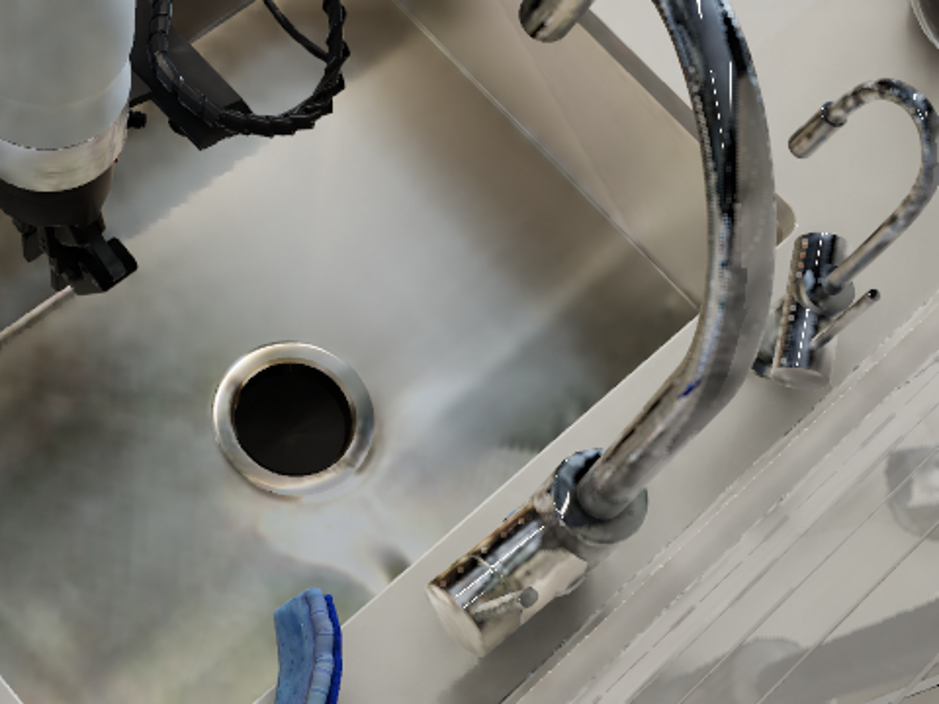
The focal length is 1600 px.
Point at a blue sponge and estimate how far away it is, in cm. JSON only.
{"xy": [315, 648], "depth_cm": 80.9}
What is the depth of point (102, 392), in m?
1.094
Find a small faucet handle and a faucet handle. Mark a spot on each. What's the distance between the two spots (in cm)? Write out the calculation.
Small faucet handle: at (810, 352), depth ≈ 90.4 cm
Faucet handle: at (472, 615), depth ≈ 80.8 cm
Offset in the image plane ≈ 24.0 cm
Depth offset = 90.4 - 80.8 = 9.6 cm
Total distance = √(offset in the image plane² + depth offset²) = √(24.0² + 9.6²) = 25.8 cm
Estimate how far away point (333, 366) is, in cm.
112.5
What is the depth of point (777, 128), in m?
1.054
